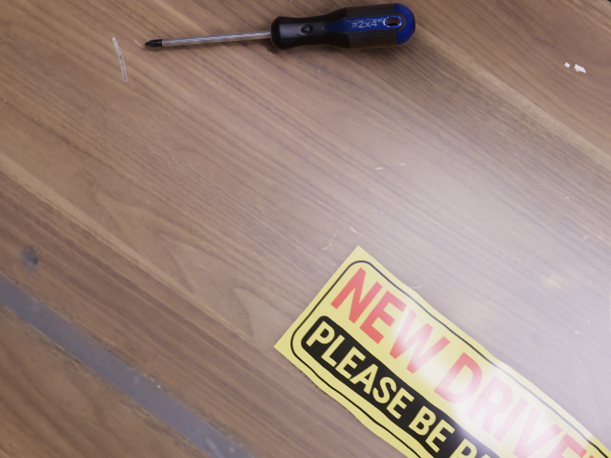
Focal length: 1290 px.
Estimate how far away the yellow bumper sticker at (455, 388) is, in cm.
96.8
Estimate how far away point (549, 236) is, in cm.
99.3
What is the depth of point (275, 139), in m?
1.012
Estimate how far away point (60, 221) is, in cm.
99.3
